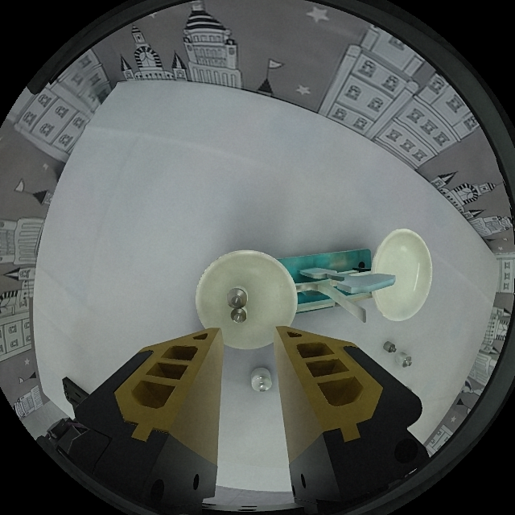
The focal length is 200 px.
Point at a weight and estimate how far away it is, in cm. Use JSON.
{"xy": [236, 299], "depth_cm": 12.0}
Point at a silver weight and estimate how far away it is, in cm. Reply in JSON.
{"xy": [259, 383], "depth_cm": 19.2}
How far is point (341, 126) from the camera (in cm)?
22.5
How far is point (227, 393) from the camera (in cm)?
21.4
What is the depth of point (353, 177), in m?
0.224
